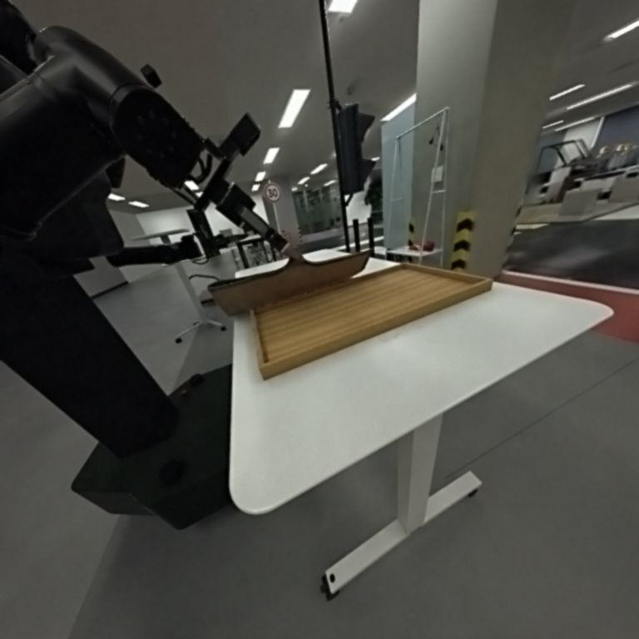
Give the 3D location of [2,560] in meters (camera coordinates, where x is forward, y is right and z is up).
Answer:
(0.795, -1.282, -0.976)

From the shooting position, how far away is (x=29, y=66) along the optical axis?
399 mm

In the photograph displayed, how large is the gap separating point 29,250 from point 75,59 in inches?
19.69

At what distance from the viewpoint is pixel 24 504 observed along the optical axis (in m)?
0.973

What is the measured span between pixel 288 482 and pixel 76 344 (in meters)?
0.770

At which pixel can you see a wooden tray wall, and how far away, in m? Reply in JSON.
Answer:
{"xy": [433, 271], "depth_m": 0.535}

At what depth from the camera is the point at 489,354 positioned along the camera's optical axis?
0.270m

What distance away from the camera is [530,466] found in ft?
2.526

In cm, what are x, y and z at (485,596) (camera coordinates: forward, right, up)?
(54.4, 46.0, -76.6)

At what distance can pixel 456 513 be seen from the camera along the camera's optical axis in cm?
69.2

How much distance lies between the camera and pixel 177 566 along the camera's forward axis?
2.285 ft

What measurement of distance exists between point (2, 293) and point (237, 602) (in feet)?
3.528

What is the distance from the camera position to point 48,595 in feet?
2.257

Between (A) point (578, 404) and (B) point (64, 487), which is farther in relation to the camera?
(B) point (64, 487)

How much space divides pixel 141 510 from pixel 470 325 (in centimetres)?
119.6

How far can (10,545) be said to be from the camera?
2.741 feet

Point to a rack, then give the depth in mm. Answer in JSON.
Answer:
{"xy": [420, 255], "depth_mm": 1983}

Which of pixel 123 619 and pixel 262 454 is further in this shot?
pixel 123 619
